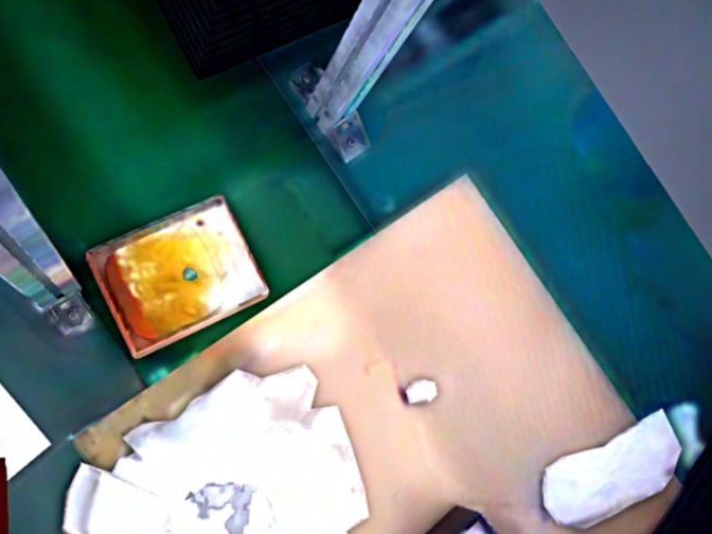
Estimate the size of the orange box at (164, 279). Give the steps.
Real size ≈ 15.9 cm
Endpoints: (109, 306), (245, 241)
Size in the image = √((245 − 109)² + (306 − 241)²) = 151 px
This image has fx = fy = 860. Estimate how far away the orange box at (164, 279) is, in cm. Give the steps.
Distance = focal length × real size / size in the image = 860 × 15.9 / 151 = 90.6 cm
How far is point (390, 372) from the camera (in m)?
0.956
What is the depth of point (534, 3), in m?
1.073
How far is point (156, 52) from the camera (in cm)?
95.3
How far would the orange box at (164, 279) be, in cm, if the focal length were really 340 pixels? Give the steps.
Distance = focal length × real size / size in the image = 340 × 15.9 / 151 = 35.8 cm
